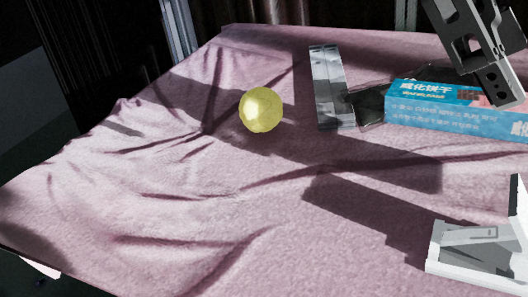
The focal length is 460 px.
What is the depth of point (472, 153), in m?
0.609
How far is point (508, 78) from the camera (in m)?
0.315
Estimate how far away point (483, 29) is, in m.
0.288
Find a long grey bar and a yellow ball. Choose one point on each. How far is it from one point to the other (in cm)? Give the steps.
Long grey bar: at (341, 115), depth ≈ 69.1 cm
Yellow ball: at (252, 108), depth ≈ 67.2 cm
Difference in the image plane ≈ 13.5 cm
Depth difference = 69.1 - 67.2 = 1.9 cm
Total distance = √(difference in the image plane² + depth difference²) = √(13.5² + 1.9²) = 13.6 cm
